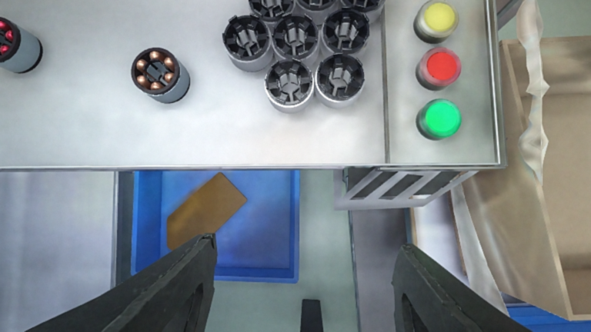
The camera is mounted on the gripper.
**Question:** Of the green button at (439, 114) and the spot at (158, 185), is the latter farther from the camera?
[A] No [B] Yes
**Answer:** B

**Question:** Does the empty stator core at (289, 29) lie beyond 10 centimetres of the camera?
[A] No [B] Yes
**Answer:** B

**Question:** the depth at the spot at (252, 199)?
[A] 50.2 centimetres [B] 105.2 centimetres [C] 220.3 centimetres [D] 24.0 centimetres
**Answer:** B

**Question:** How far from the camera would you say the spot at (82, 234) is?
[A] 300.7 centimetres [B] 94.3 centimetres [C] 537.2 centimetres [D] 168.4 centimetres
**Answer:** B

**Question:** How far off is the spot at (187, 251) from whoever took this picture?
[A] 5.7 centimetres [B] 3.9 centimetres [C] 8.2 centimetres [D] 11.8 centimetres
**Answer:** C

**Question:** Which object has the greater depth, the spot at (480, 11) or the spot at (58, 197)?
[A] the spot at (58, 197) [B] the spot at (480, 11)
**Answer:** A

**Question:** Taking 200 centimetres as the threshold, is the spot at (48, 274) beyond it from the camera?
[A] Yes [B] No
**Answer:** B

